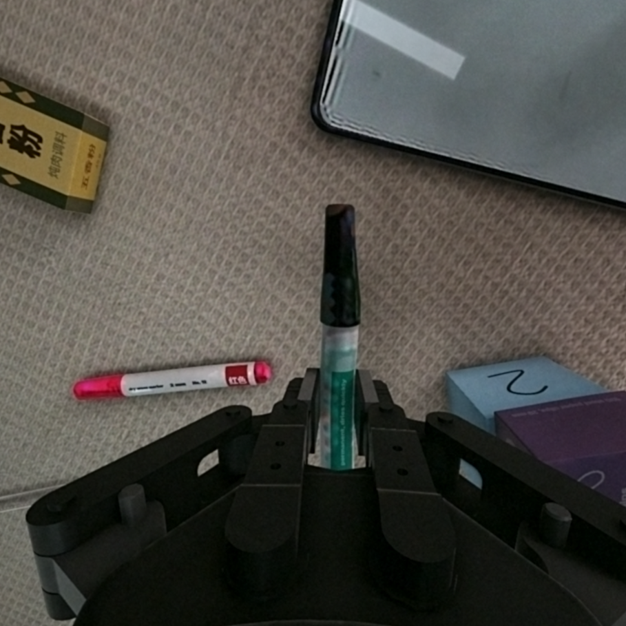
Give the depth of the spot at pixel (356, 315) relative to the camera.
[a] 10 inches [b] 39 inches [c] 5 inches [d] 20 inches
[c]
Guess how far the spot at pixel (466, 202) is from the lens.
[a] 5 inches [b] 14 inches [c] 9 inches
[c]
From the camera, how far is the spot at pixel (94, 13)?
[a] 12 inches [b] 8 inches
[b]
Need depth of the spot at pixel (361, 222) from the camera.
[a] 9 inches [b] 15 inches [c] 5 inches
[a]
